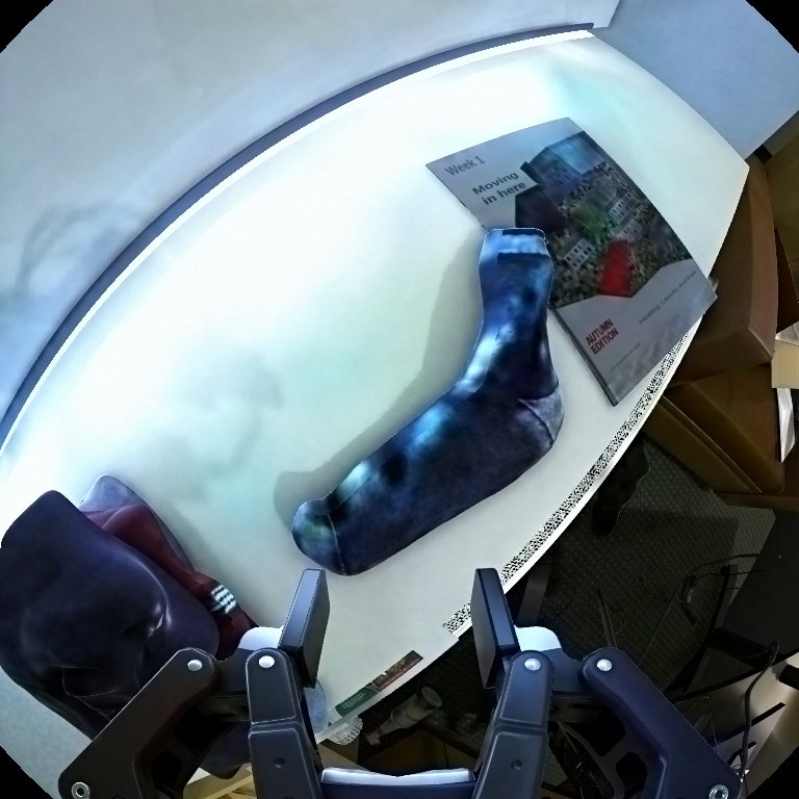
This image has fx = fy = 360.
<question>left or right of the jaws: the spot at [637, 203]
(A) right
(B) left</question>
<answer>A</answer>
<question>Measure how far the printed magazine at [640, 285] is from the gripper's fingertips.
(A) 33.4 cm
(B) 65.7 cm</question>
<answer>A</answer>
<question>Work out how far the gripper fingertips are from the spot at [415, 475].
(A) 1.7 cm
(B) 12.2 cm
(C) 6.3 cm
(D) 3.3 cm</question>
<answer>B</answer>
